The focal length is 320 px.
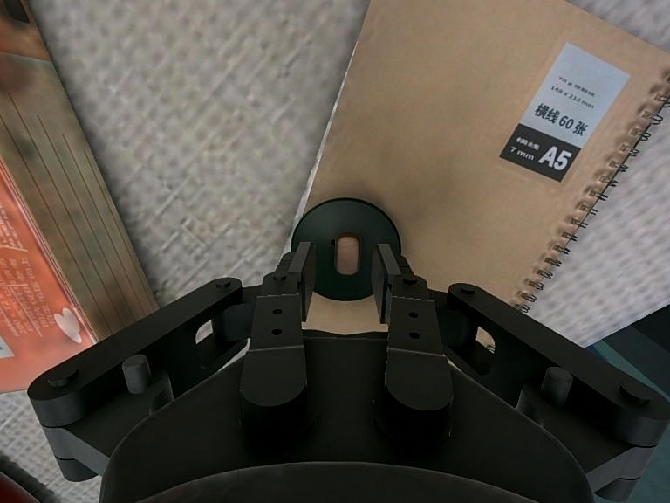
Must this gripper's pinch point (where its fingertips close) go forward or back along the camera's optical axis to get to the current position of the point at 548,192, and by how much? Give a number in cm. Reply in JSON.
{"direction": "forward", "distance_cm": 2.2}

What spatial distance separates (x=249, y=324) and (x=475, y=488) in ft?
0.31

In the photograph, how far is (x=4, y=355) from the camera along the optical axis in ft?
0.57

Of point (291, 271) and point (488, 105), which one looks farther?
point (488, 105)

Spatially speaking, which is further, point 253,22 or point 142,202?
point 142,202

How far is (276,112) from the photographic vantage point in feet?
0.57

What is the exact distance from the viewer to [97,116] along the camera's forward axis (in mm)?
178

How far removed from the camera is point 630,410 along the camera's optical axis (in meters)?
0.06

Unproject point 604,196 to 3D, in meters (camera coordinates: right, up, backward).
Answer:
(0.144, 0.030, -0.172)

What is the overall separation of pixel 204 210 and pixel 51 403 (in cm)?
14.5

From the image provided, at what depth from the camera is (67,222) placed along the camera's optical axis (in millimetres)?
162

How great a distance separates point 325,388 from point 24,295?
0.18m

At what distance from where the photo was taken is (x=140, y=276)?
0.21 m

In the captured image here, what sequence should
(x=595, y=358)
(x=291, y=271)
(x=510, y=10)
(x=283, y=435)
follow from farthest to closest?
(x=510, y=10)
(x=291, y=271)
(x=595, y=358)
(x=283, y=435)

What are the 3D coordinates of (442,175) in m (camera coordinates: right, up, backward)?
(0.058, 0.041, -0.174)

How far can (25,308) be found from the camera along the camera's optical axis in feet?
0.54

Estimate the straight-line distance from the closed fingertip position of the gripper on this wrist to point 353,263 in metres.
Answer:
0.02

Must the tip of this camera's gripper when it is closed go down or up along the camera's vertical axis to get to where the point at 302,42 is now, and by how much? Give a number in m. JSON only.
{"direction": "up", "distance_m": 0.112}

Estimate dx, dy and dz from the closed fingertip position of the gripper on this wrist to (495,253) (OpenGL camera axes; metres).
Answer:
(0.091, 0.006, -0.036)

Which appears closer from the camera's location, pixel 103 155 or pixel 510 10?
pixel 510 10

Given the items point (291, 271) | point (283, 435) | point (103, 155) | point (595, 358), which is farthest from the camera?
point (103, 155)

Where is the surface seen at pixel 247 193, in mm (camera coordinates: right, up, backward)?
(-52, 34, -191)

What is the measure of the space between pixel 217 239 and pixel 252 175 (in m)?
0.05

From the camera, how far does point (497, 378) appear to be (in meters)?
0.09

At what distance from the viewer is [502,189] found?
0.18 meters

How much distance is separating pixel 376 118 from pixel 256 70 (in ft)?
0.22

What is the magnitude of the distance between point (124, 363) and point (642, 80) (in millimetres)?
237
